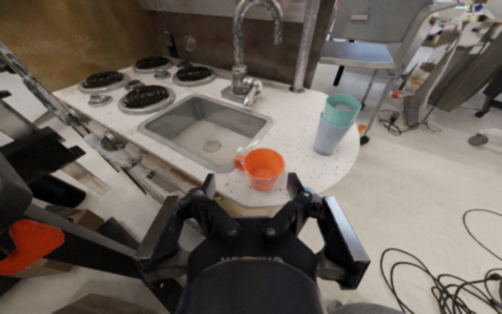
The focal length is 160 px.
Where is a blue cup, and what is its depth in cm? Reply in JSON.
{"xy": [322, 142], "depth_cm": 26.7}
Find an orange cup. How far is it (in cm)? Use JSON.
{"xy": [263, 166], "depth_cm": 26.3}
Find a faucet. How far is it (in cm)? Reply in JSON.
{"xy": [271, 5], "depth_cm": 29.3}
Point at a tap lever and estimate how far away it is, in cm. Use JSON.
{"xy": [253, 88], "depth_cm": 37.3}
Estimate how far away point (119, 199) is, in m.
0.853
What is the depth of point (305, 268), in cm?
9.4
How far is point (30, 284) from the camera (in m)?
0.618
